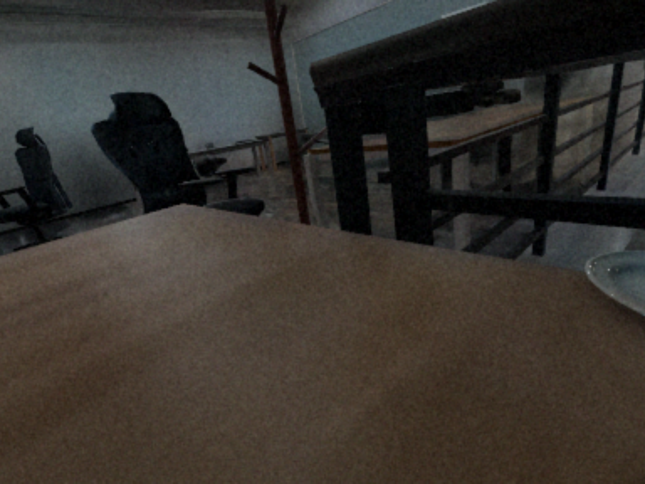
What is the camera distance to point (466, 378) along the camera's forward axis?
0.738 feet

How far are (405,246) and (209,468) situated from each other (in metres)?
0.330

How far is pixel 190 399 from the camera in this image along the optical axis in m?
0.244

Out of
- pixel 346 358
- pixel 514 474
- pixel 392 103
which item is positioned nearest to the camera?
pixel 514 474

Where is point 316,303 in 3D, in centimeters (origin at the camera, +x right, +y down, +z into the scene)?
(-0.6, 6.2, 34.3)

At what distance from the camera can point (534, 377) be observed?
0.716ft

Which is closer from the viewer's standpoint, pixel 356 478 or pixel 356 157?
pixel 356 478

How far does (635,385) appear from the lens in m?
0.202

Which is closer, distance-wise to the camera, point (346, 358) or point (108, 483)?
point (108, 483)

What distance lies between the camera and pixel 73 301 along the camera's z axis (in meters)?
0.433

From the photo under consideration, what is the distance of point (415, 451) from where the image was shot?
18.4 centimetres

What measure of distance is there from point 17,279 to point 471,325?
66.5cm

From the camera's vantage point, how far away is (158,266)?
50.9cm

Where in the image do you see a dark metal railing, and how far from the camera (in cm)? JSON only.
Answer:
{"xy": [587, 39], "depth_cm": 35.0}

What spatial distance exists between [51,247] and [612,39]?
0.947 meters

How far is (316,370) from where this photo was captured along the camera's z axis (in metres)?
0.252

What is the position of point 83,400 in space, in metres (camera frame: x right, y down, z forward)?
(-0.181, 0.120, 0.258)

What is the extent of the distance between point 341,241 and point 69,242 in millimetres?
607
